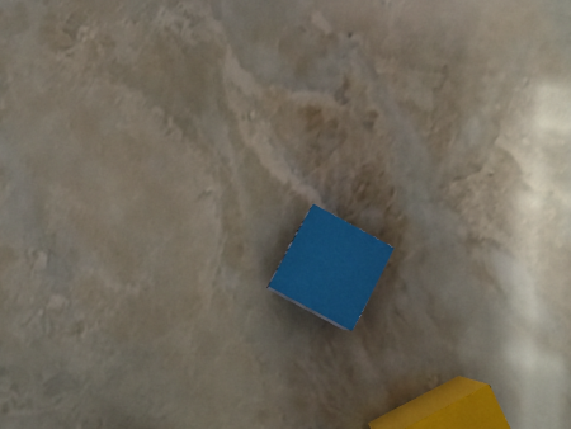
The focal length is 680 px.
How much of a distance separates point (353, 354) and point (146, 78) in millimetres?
129

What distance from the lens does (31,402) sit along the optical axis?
242 mm

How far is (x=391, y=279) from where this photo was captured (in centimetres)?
25.6

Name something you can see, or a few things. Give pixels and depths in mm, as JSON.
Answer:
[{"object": "blue toy brick", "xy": [341, 282], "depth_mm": 231}]

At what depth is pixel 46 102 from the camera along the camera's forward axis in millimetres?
257

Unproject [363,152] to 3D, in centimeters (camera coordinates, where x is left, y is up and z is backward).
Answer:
(-3.0, 2.4, -26.3)

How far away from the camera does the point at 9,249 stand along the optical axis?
0.816ft

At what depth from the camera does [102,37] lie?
0.859ft

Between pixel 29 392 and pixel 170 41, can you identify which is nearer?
pixel 29 392

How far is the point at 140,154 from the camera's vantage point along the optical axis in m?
0.257

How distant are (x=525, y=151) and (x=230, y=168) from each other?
0.385 ft

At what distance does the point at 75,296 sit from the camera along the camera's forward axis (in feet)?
0.813

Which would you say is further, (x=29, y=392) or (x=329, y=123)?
(x=329, y=123)

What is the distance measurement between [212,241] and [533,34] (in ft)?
0.509

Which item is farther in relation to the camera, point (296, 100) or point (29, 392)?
point (296, 100)

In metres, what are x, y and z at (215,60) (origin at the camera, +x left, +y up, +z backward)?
(0.027, 0.059, -0.264)

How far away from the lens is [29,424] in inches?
9.48

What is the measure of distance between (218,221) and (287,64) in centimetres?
6.7
